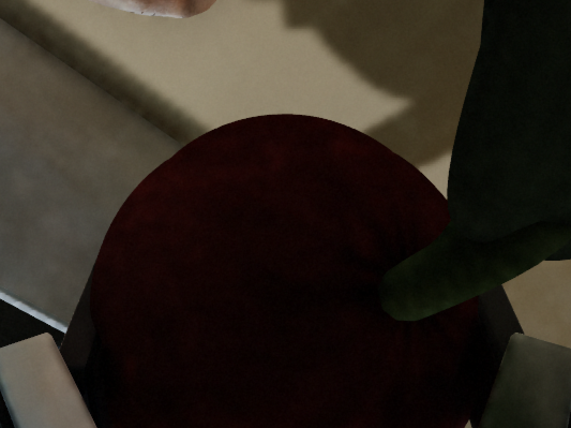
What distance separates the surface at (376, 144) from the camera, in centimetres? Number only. 14.4
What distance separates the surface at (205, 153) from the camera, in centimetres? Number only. 13.4
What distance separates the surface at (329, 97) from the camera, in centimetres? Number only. 27.2
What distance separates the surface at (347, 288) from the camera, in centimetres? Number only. 12.0
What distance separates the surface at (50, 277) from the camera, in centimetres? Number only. 22.1
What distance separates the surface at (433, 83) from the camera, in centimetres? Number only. 26.6
